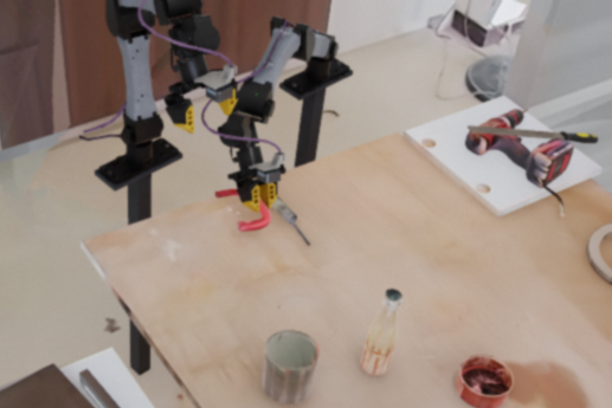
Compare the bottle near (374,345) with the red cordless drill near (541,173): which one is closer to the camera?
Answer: The bottle
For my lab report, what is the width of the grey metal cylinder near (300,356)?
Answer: Approximately 0.10 meters
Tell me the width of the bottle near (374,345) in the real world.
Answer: Approximately 0.06 meters
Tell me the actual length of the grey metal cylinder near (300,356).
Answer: Approximately 0.14 meters
